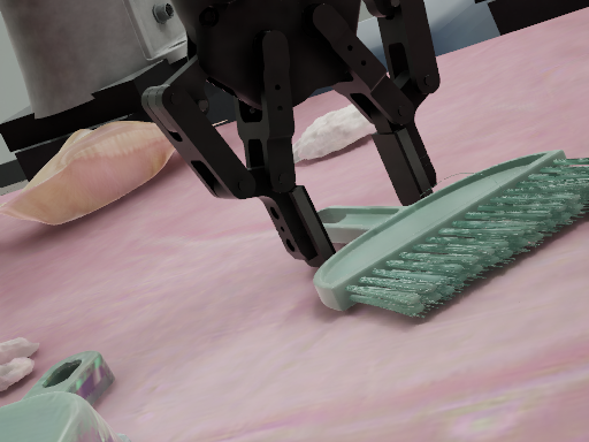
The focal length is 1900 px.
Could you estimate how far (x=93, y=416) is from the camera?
0.700m

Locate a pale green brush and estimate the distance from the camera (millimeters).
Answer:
(398, 235), 802 millimeters

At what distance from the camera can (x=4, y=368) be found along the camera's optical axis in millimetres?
876

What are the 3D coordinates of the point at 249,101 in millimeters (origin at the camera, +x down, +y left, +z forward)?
(-51, 20, 820)

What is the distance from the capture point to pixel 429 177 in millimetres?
851

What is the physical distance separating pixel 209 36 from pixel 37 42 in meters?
0.787

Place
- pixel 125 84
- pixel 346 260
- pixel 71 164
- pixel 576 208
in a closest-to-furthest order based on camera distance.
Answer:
pixel 576 208, pixel 346 260, pixel 71 164, pixel 125 84

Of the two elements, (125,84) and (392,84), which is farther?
(125,84)

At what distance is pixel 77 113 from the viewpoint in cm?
157.3

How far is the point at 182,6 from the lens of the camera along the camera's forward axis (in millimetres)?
802

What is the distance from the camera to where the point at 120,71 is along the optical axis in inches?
61.23

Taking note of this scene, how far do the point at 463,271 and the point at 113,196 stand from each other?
0.507m

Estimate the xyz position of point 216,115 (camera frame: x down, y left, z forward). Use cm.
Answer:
(-8.9, 6.6, 161.2)

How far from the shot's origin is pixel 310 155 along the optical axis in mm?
1053

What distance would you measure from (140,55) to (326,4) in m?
0.759

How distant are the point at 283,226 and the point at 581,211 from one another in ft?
0.482

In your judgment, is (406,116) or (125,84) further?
(125,84)

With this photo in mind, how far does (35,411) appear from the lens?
71.2 cm

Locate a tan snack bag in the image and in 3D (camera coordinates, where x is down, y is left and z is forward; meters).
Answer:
(60, 191), at (-0.018, 0.145, 1.179)
